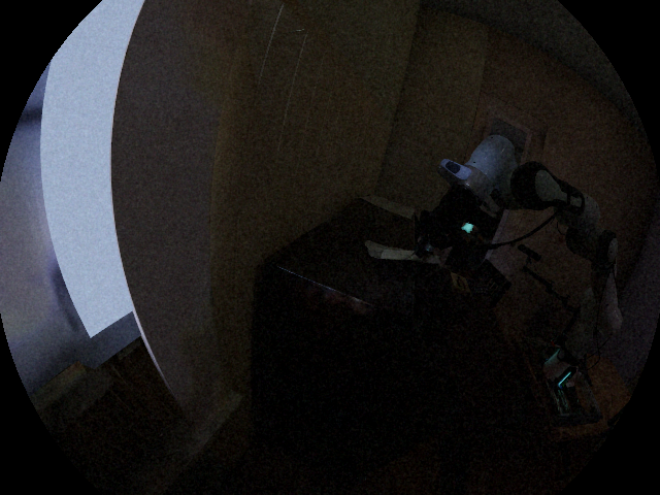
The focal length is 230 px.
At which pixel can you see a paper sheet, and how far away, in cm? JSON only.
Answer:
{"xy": [408, 216], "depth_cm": 100.0}

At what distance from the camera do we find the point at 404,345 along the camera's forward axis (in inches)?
13.93

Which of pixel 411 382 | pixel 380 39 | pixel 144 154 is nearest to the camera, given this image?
pixel 144 154

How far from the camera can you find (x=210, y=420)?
367 mm

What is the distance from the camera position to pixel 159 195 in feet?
0.552

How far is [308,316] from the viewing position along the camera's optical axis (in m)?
0.400

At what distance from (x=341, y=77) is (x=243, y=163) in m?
0.367

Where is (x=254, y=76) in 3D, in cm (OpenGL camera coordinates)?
(-9.7, 21.8, -23.0)

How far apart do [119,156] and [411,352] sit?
1.504 ft

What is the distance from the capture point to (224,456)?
0.524m

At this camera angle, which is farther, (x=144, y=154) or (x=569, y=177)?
(x=569, y=177)

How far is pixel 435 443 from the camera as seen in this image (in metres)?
0.927

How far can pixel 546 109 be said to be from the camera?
0.965 metres

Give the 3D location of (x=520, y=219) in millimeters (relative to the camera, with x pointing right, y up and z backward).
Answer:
(1447, 216, -1338)

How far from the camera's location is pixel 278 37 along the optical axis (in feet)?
0.734

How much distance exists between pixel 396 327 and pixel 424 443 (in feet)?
4.128

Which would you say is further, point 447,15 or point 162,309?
point 447,15

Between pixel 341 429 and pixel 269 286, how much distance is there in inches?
18.86
